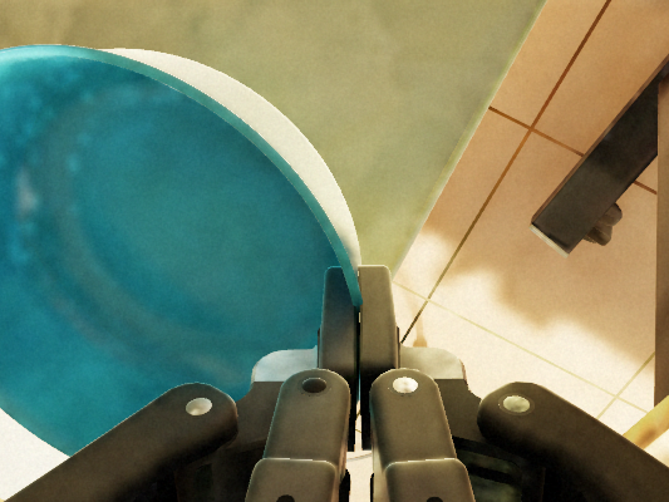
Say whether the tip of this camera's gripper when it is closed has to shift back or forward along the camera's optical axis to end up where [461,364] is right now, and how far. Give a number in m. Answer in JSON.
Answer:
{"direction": "back", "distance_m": 0.033}

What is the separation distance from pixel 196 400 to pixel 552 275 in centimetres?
124.6

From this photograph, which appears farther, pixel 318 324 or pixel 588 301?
pixel 588 301

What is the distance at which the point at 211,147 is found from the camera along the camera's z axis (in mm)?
207

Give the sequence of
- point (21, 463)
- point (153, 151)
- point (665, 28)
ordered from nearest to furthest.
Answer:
point (153, 151) < point (21, 463) < point (665, 28)

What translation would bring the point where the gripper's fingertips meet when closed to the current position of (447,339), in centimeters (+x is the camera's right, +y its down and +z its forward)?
(19.0, 14.1, 126.9)

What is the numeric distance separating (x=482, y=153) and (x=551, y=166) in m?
0.10

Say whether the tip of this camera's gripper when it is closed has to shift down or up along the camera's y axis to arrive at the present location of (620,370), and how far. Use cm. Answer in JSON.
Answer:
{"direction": "down", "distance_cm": 18.6}

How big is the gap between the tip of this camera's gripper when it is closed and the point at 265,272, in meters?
0.04

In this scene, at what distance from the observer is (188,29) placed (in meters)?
0.25

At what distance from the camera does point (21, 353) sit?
22.9 centimetres

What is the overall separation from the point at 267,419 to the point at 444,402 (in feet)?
0.10

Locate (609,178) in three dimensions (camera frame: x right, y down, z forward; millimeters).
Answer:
(360, -94, 1101)

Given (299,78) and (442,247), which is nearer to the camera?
(299,78)

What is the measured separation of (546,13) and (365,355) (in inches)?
41.80

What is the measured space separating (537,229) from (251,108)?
1043 mm

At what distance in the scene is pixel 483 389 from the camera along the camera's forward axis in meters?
1.49

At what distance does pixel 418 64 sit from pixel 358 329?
0.303ft

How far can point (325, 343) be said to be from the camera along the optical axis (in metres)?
0.16

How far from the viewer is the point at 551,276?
1.33 metres

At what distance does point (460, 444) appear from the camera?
0.14 m

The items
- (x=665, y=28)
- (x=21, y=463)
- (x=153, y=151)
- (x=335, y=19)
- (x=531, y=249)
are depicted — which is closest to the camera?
(x=153, y=151)

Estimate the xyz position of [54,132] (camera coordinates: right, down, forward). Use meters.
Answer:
(-0.071, -0.030, 0.216)

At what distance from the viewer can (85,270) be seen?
23.9 centimetres

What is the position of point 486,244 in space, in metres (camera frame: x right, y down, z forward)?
(0.241, -0.011, 1.336)

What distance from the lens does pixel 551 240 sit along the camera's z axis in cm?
117.3
